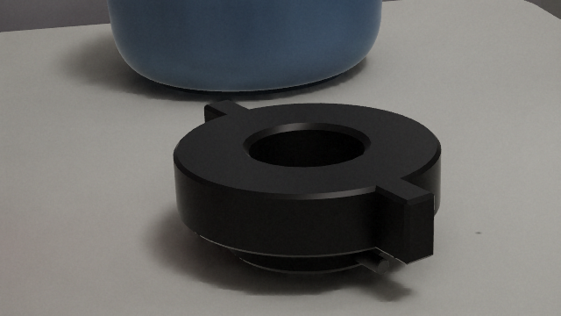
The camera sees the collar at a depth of 27.8cm.
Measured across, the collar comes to 6.5cm.
